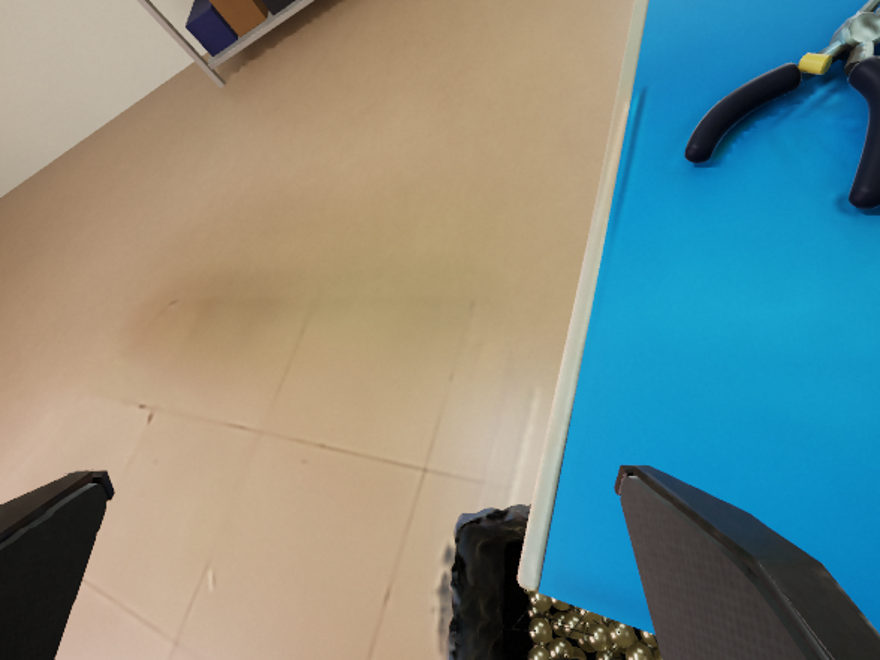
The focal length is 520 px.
The black handled pliers @ (864, 63) sideways from the fingers: how far (centimeters)? Number only. Count left as positive.
-21.2
How far the fingers are from pixel (725, 8) (centimeters)? Number only.
36.8
Align with pixel (606, 279): left or right?
right
Which direction and how far sideways to align the fingertips with pixel (859, 585) (centimeters)? Number only. Use signs: + is left.
-15.7
If the hand keeps moving straight where it points, how far until the fingertips are level with the black handled pliers @ (864, 63) (centimeters)? Number only.
20.2
